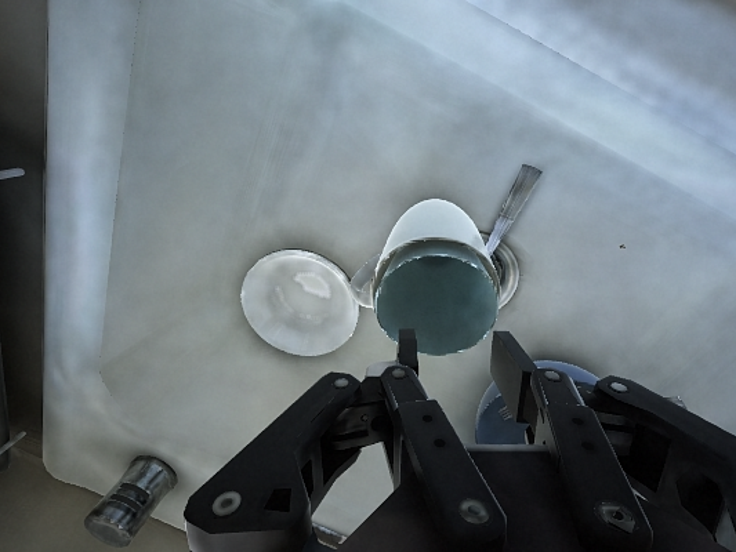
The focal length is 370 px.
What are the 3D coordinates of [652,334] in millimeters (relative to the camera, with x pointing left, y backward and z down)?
(-323, -395, 66)

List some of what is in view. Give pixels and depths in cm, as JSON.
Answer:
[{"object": "white dish", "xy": [298, 283], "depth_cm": 45.1}, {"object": "chrome air gap cap", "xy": [115, 508], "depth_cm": 30.6}]

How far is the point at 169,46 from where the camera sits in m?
0.21

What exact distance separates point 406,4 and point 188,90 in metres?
0.15

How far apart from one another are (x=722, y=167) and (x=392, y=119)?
26.0 cm

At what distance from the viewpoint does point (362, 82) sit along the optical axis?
0.35 meters

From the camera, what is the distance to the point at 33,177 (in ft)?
0.81

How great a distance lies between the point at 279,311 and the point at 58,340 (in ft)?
0.71

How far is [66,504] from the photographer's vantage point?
1.287ft

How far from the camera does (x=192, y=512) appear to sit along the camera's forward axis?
2.88 inches

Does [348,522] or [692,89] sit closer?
[692,89]

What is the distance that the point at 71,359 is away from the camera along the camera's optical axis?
298mm

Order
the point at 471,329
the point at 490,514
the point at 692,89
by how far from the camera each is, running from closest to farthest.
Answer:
1. the point at 490,514
2. the point at 692,89
3. the point at 471,329

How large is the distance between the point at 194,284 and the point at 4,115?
0.19 metres

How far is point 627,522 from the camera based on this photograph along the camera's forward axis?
6.2 cm

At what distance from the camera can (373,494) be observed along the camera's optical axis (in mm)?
372

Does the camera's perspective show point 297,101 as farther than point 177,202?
Yes

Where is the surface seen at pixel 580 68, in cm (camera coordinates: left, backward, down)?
(-9.8, -16.1, -9.5)
